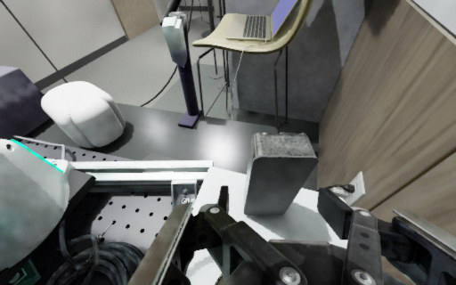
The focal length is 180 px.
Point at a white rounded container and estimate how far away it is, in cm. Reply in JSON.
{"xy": [67, 109], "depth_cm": 33.2}
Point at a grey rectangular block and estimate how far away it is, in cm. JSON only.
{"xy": [289, 171], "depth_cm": 15.5}
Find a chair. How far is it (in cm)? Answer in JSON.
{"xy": [218, 43], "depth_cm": 77.0}
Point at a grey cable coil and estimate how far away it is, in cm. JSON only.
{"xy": [85, 258], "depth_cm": 24.1}
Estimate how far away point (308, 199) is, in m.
0.251
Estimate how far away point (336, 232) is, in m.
0.126
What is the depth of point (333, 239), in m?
0.218
